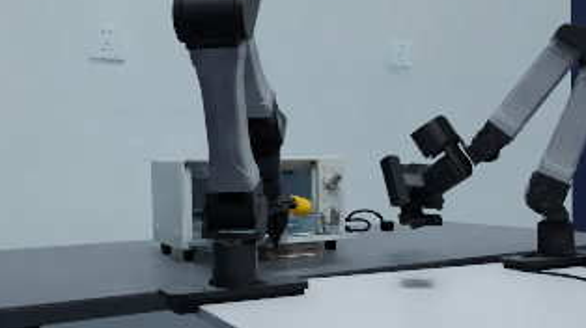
Measured from the camera, the closer of the surface at (271, 95) and the surface at (318, 181) is the surface at (271, 95).
From where the picture was taken, the surface at (351, 287) is about 107.5cm away.
As the crow flies, the surface at (558, 43) to the surface at (538, 92) is 8.6cm.
Comparing the surface at (258, 222) and the surface at (83, 287), the more distant object is the surface at (83, 287).
The photo places the surface at (538, 92) at a depth of 124.9cm.
